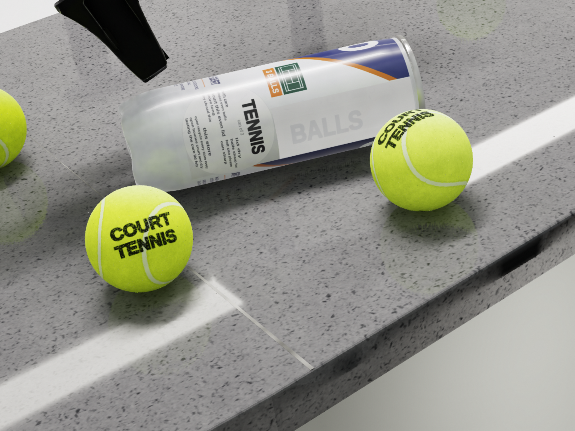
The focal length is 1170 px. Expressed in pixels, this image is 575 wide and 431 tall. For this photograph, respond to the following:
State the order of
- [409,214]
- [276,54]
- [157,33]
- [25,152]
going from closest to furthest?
[409,214] < [25,152] < [276,54] < [157,33]

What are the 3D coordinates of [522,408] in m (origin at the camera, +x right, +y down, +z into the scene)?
(0.174, 0.143, 0.866)

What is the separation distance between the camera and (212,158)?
2.662 feet

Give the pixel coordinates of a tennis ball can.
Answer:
[215, 127]

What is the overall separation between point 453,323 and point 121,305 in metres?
0.206

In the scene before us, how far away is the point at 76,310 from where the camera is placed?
735 mm

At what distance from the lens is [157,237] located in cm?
70.4

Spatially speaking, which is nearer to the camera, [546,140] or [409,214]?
[409,214]

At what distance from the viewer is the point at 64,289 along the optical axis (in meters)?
0.758

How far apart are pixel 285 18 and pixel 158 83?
0.157m

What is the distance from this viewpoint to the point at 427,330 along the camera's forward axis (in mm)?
703

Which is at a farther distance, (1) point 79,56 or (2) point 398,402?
(1) point 79,56

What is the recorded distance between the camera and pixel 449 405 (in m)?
0.814

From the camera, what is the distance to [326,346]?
2.197 ft

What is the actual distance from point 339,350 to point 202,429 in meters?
0.093

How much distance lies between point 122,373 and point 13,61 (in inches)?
20.37

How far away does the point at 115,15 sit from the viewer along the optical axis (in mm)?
767

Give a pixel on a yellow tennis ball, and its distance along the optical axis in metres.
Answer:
(134, 225), 0.702 metres

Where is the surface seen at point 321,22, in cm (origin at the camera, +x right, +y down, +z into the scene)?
(3.1, -17.8, 107.9)
